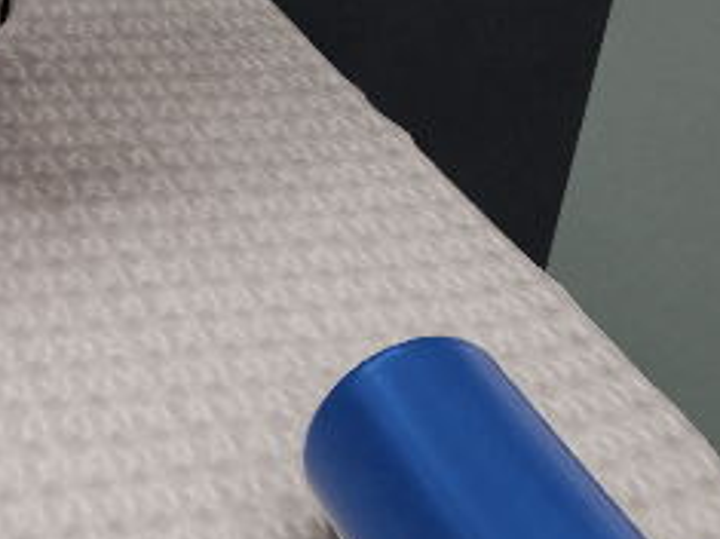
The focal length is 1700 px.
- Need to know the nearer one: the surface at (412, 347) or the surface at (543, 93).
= surface at (412, 347)
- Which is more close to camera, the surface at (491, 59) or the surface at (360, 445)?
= surface at (360, 445)
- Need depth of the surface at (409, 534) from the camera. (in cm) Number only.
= 25.3
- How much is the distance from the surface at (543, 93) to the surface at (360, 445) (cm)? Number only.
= 56.3
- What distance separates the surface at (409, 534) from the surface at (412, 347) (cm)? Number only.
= 3.4
